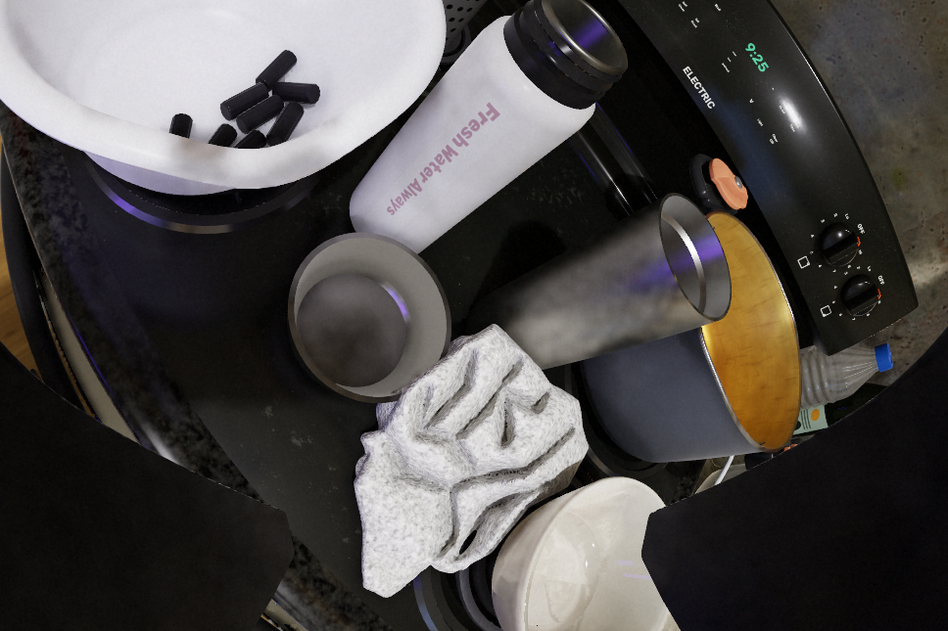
- quick one: wrist camera frame, up or down for the fingers to point at the dark grey tumbler at (619, 271)
= up
- Measure the sideways offset of the surface at (227, 373) from the jaws. I need it in millimeters. Leave out the unit. Count right as positive.
= -152
- Would lining up on the white bottle at (493, 99) mean heading right?
= Yes.
- Find the left/right offset of the surface at (407, 454) relative to the tips of the gripper. I need it in millimeters. Leave out the unit. Use signs: + is right.
= -39
